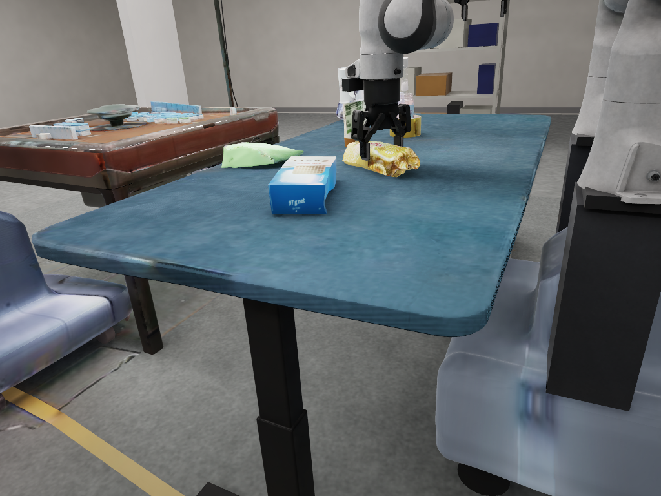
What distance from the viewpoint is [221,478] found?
1220mm

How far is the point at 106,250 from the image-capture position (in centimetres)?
67.1

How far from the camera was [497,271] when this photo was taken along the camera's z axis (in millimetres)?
549

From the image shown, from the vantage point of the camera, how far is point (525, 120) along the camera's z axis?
1521 mm

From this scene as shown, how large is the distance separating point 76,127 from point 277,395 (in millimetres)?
1578

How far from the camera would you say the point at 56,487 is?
1223 millimetres

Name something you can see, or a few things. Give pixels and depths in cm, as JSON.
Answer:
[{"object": "light green pouch", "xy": [255, 157], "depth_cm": 107.5}, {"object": "yellow snack packet", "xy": [403, 161], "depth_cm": 93.4}, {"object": "long white block", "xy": [59, 130], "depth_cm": 182.0}]

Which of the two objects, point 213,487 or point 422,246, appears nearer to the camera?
point 422,246

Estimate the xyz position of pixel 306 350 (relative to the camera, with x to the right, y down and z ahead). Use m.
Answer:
(-0.090, 0.380, 1.721)

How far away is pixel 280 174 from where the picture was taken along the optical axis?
82.4 cm

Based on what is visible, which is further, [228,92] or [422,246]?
[228,92]

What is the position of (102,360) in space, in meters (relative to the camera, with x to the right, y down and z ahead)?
(-0.850, 0.418, 1.731)

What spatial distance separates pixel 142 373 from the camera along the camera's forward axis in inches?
64.73

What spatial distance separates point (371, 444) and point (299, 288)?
0.925 metres

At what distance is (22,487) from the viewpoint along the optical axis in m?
1.228

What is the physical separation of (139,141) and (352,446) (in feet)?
3.872

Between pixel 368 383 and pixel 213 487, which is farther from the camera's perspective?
pixel 368 383

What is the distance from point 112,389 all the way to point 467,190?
1.358 m
